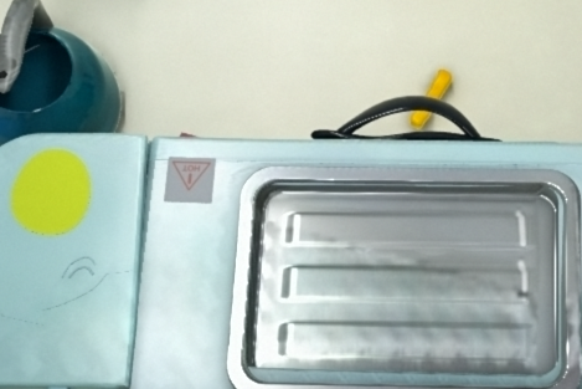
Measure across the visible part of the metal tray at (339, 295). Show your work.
Physical size: about 23.0 cm
Edges: (233, 277), (580, 277)
Size in pixels = 580 - 233 = 347 px
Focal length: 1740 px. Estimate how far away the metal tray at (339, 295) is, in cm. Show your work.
Depth = focal length * physical size / size in pixels = 1740 * 23.0 / 347 = 115.3 cm
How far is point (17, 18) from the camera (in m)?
1.336
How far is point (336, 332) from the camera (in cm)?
114.6
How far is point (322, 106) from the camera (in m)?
1.435
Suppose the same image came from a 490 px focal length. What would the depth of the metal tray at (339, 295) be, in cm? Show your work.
Depth = focal length * physical size / size in pixels = 490 * 23.0 / 347 = 32.5 cm
